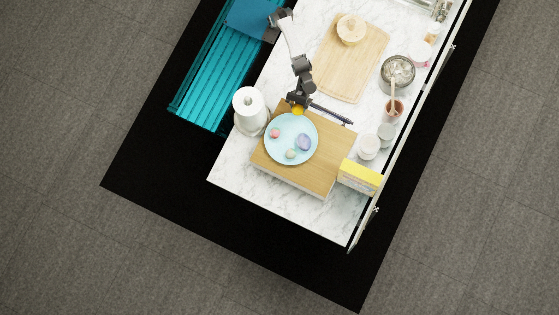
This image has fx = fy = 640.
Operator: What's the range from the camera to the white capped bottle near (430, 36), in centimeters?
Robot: 307 centimeters
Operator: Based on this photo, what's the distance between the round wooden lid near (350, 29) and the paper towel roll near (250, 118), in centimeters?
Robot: 67 centimeters
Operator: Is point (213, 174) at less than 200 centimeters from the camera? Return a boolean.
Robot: false
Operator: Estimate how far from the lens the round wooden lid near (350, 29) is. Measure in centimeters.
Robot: 308 centimeters
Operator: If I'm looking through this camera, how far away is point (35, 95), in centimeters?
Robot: 397 centimeters
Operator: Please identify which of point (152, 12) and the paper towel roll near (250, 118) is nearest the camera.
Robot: the paper towel roll near (250, 118)
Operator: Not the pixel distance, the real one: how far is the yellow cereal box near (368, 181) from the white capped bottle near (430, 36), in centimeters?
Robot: 82 centimeters
